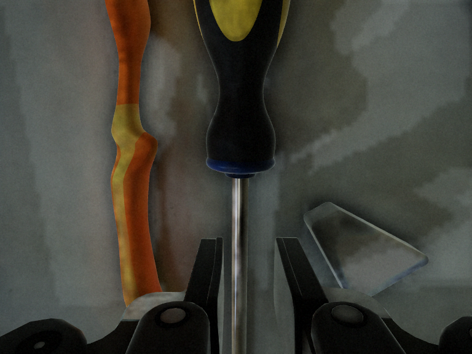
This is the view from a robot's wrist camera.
**Which direction and how far sideways to align the fingertips with the clear wedge-shaped block at (378, 252)? Roughly is fine. Answer in a sentence.**
The side-to-side move that centers the gripper on the clear wedge-shaped block at (378, 252) is 4 centimetres to the right.

**Which direction and how far sideways to align the fingertips with point (2, 128)? Roughly is fine. Answer in a sentence.**
The side-to-side move that centers the gripper on point (2, 128) is 9 centimetres to the left.

**Which direction and how far sideways to align the fingertips with point (171, 201)? Roughly is fine. Answer in a sentence.**
The side-to-side move that centers the gripper on point (171, 201) is 3 centimetres to the left.

**Which direction and how far sideways to align the fingertips with point (453, 158)? Roughly is fine. Answer in a sentence.**
The side-to-side move that centers the gripper on point (453, 158) is 8 centimetres to the right.

**In the wrist camera, up or down from the end effector centerline, how far is point (2, 128)? Roughly is fine. Answer in a sentence.**
For the arm to point straight at point (2, 128), its up/down shift in the gripper's own frame is 4 centimetres up.

**Along the direction of approach, how far does point (2, 128) lie ahead of the tips? Roughly is fine. Answer in a sentence.**
The fingertips would come level with point (2, 128) after a forward move of 2 centimetres.

**What advance is still needed to bring the fingertips level with point (453, 158)? Roughly is fine. Answer in a sentence.**
The gripper's remaining advance to be level with point (453, 158) is 2 centimetres.

